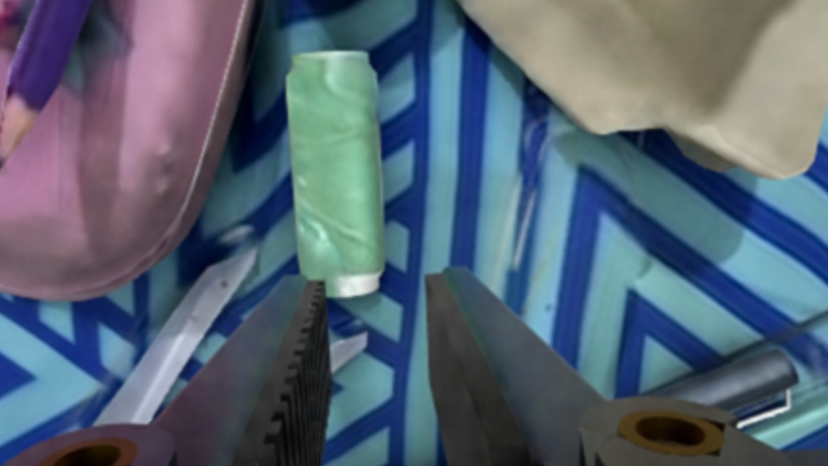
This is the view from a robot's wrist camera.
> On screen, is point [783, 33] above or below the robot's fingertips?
Above.
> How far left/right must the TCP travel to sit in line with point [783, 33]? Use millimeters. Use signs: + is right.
69
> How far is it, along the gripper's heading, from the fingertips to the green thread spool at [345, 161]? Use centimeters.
4.2
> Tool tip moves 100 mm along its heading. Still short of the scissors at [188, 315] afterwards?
No.
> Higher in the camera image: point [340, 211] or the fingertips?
Point [340, 211].
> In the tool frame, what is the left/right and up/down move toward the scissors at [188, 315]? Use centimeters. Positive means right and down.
[-5.0, 1.4]
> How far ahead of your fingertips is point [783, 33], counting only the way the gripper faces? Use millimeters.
9
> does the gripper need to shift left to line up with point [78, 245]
Yes.
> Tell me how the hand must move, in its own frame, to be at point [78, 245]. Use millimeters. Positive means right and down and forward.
[-60, -12, 21]
